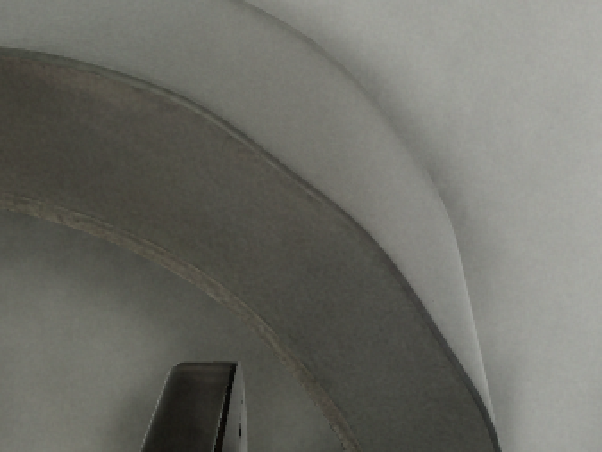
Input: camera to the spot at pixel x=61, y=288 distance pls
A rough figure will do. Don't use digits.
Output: Fourteen centimetres
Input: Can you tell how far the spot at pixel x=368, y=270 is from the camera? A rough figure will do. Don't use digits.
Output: Eight centimetres
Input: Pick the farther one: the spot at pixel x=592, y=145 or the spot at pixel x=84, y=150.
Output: The spot at pixel x=592, y=145
